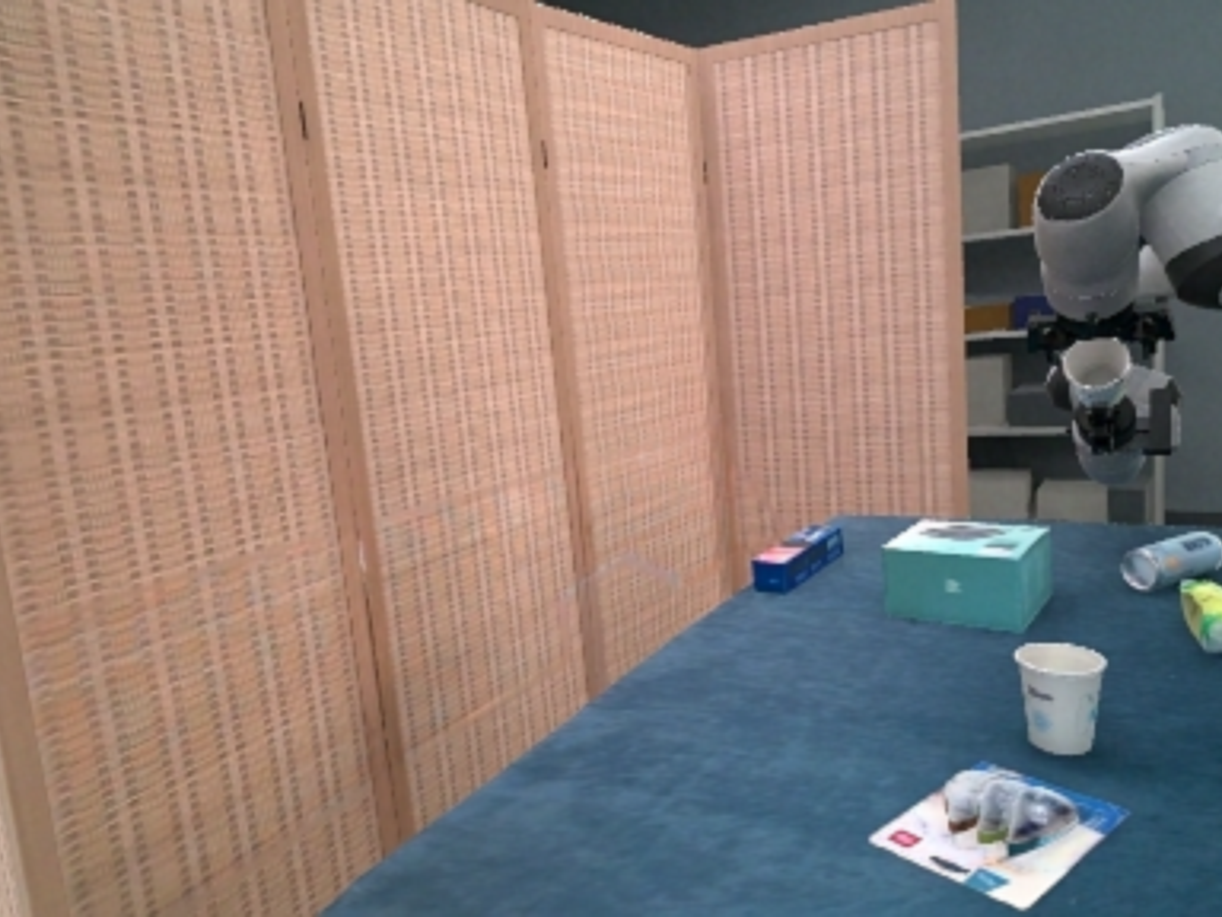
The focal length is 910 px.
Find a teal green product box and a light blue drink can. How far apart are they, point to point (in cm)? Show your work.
Teal green product box: at (981, 561), depth ≈ 111.9 cm
Light blue drink can: at (1172, 561), depth ≈ 118.9 cm
Gap in the image plane ≈ 28.0 cm
Depth gap = 118.9 - 111.9 = 7.0 cm
Total distance = √(gap in the image plane² + depth gap²) = √(28.0² + 7.0²) = 28.9 cm
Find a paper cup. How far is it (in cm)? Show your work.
Pixel: (1051, 711)
Opposite edges: (1061, 643), (1061, 754)
Size in pixels = 754 - 643 = 111 px
Physical size ≈ 10.1 cm
Distance from the camera = focal length × physical size / size in pixels = 910 × 10.1 / 111 = 82.8 cm
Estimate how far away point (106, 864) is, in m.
0.933
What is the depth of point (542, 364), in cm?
155.0
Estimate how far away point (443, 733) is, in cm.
136.4
